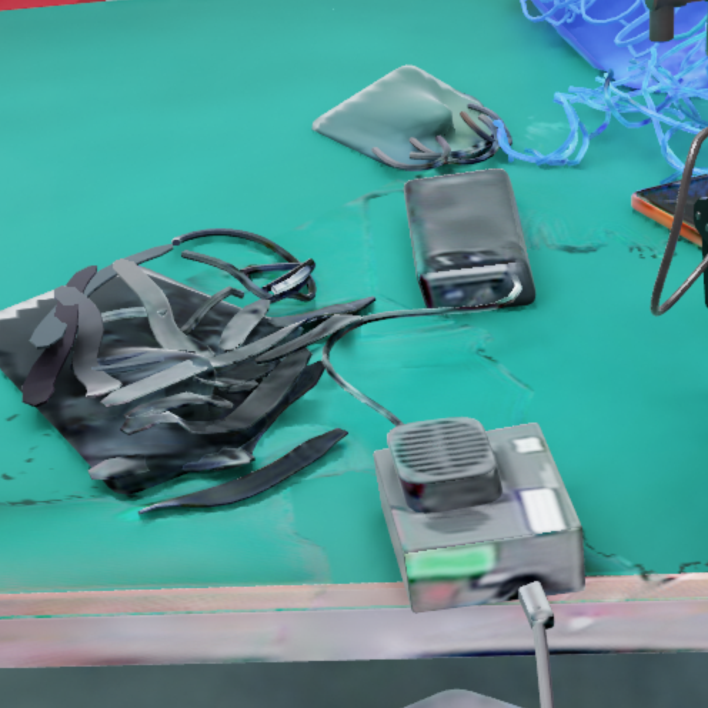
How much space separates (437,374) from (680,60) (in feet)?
1.603

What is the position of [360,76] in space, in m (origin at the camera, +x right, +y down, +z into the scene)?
(0.006, -0.267, 1.078)

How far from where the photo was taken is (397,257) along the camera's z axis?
0.721 m

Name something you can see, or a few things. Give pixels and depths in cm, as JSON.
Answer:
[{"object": "grey power box", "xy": [466, 497], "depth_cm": 44.1}]

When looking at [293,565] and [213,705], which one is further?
[213,705]

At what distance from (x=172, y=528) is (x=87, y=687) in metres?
0.999

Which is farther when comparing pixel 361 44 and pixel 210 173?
pixel 361 44

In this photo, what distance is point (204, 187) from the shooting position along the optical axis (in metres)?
0.864

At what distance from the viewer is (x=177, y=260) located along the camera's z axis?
29.59 inches

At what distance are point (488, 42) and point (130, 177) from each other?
0.432 metres

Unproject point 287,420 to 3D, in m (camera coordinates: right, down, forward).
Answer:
(-0.034, 0.034, 0.569)

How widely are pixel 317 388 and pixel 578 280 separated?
0.598 ft

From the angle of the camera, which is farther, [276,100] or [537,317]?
[276,100]

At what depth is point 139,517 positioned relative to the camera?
512mm

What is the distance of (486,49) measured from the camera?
111.5 centimetres

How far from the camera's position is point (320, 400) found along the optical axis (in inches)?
22.92

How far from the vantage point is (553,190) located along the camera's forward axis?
79.0 centimetres

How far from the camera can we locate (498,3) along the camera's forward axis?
1270 mm
